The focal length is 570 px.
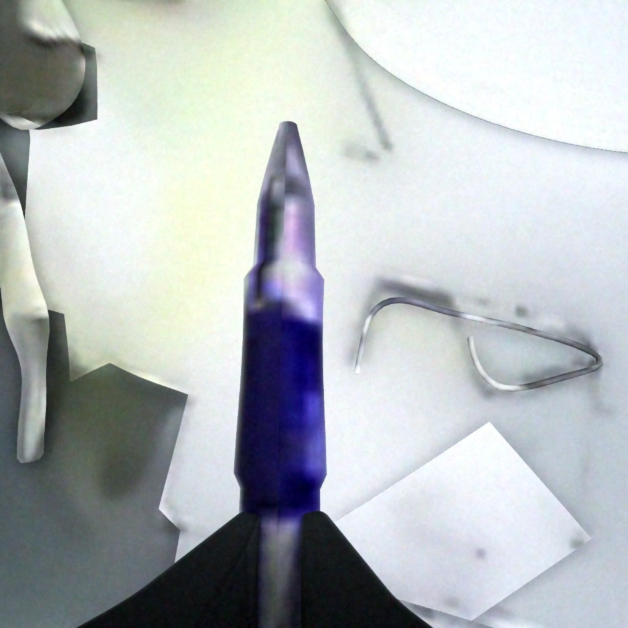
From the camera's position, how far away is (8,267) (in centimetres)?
24.5

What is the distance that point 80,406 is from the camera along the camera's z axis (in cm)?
24.0

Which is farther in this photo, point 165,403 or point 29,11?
point 29,11

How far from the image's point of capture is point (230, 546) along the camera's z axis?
2.42 inches

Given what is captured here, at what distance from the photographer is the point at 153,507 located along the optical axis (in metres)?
0.230

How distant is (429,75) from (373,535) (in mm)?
209

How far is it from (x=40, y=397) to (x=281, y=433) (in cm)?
19.0

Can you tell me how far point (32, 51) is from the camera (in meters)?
0.270

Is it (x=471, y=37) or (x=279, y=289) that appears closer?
(x=279, y=289)

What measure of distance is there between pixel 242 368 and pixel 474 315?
0.608ft

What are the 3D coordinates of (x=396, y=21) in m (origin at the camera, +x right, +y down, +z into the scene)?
(0.037, -0.132, 0.258)

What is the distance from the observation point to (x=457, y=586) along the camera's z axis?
221mm

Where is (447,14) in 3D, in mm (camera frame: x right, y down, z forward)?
(59, -134, 255)

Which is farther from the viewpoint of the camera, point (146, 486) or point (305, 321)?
point (146, 486)

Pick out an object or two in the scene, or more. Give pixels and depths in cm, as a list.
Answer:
- wavy off-white strip (32, 344): 23.7 cm
- white paper (499, 514): 22.9 cm
- blue pen (290, 461): 7.6 cm

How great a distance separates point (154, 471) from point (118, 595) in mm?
47

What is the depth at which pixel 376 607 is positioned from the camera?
4.5 cm

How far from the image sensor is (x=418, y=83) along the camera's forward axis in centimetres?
28.2
